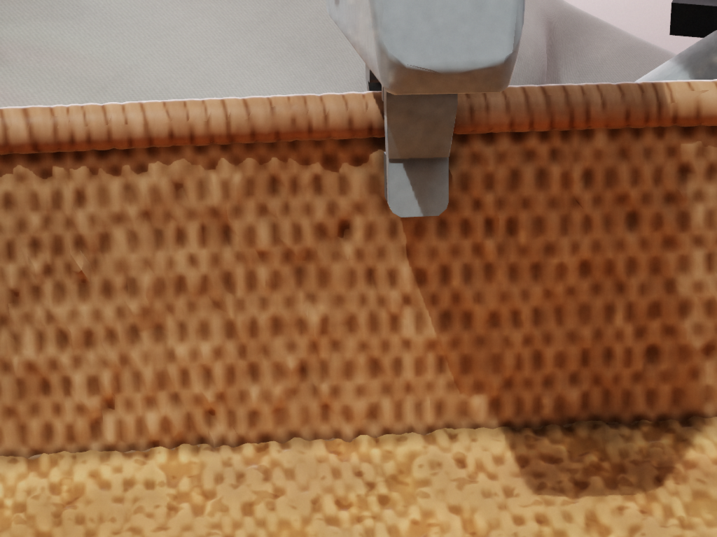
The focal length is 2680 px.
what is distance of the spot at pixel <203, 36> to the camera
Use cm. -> The spot at pixel <203, 36> is at a depth of 162.7 centimetres.
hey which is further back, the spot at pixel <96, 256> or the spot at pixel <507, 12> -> Of the spot at pixel <96, 256> and the spot at pixel <507, 12>, the camera is farther from the spot at pixel <96, 256>.
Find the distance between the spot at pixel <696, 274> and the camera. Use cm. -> The distance between the lens and the spot at pixel <696, 274> is 83.8 centimetres.
